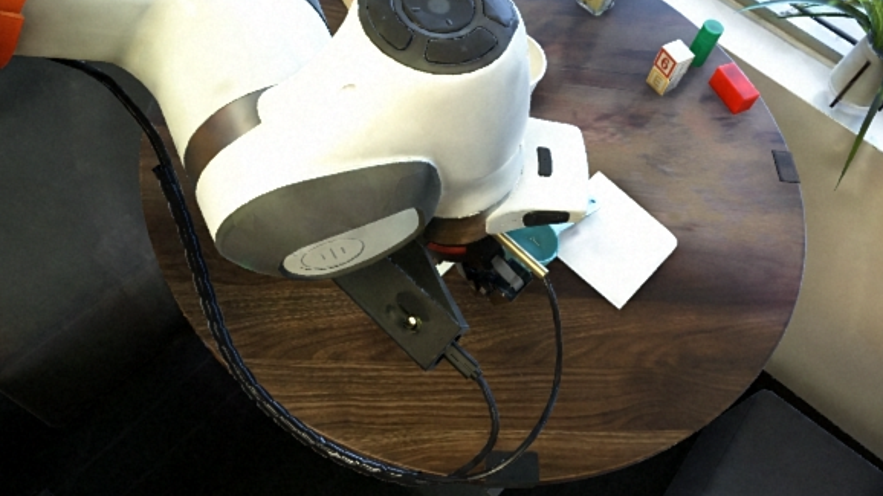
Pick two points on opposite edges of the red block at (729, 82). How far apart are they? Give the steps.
Physical span: about 6.7 cm
Endpoints: (718, 68), (750, 108)
Span in pixels = sqrt((750 - 718)^2 + (108 - 68)^2) = 51 px
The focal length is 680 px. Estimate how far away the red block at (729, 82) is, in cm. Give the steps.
Distance = focal length * physical span / span in pixels = 680 * 6.7 / 51 = 89.3 cm
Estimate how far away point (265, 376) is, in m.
0.615
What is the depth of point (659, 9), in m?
0.975
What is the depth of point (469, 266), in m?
0.540
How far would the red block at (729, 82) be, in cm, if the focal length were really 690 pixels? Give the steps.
Distance = focal length * physical span / span in pixels = 690 * 6.7 / 51 = 90.6 cm
